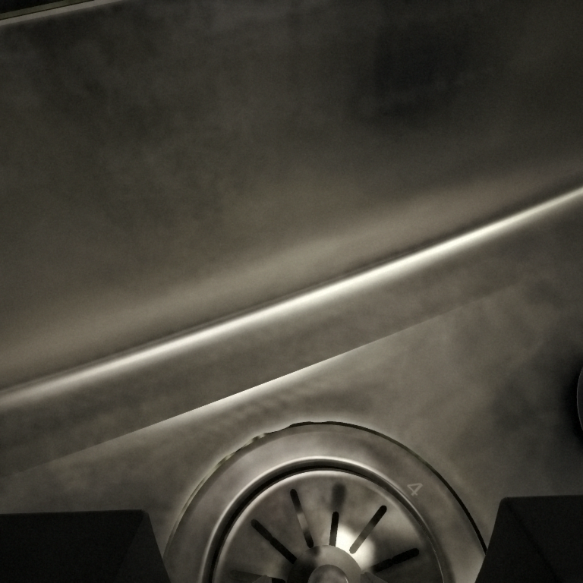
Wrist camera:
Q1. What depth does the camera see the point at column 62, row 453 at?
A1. Approximately 0.186 m

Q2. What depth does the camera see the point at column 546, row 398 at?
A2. Approximately 0.196 m

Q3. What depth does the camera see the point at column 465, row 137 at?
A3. Approximately 0.184 m

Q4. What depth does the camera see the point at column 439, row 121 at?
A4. Approximately 0.173 m

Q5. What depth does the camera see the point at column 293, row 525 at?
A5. Approximately 0.185 m

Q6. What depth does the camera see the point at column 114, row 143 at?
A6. Approximately 0.135 m

